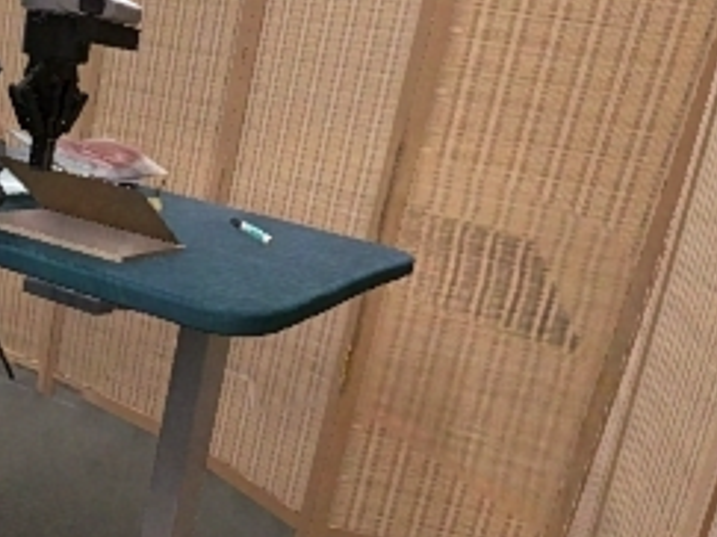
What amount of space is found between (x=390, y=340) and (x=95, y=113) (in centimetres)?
105.4

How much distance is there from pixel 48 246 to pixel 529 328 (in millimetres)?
1147

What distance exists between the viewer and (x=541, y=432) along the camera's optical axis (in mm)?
1912

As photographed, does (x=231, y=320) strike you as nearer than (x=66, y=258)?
Yes

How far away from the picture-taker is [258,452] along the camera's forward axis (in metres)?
2.05

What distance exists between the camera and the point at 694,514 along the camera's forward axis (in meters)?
0.85

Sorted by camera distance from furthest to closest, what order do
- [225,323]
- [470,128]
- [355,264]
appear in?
1. [470,128]
2. [355,264]
3. [225,323]

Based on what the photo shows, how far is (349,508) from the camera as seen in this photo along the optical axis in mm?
1934

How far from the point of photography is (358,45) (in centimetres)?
190.5

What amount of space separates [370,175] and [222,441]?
2.439ft

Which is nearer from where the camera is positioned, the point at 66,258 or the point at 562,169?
the point at 66,258

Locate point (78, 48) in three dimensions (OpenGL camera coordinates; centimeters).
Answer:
(-30.3, 23.9, -94.1)

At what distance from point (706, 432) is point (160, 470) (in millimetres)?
707

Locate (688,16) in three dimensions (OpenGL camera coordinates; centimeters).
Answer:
(59.1, 46.1, -177.7)

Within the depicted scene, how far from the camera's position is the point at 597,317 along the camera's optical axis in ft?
6.14

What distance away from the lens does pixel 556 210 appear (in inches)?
72.48

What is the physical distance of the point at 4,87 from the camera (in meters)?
2.47
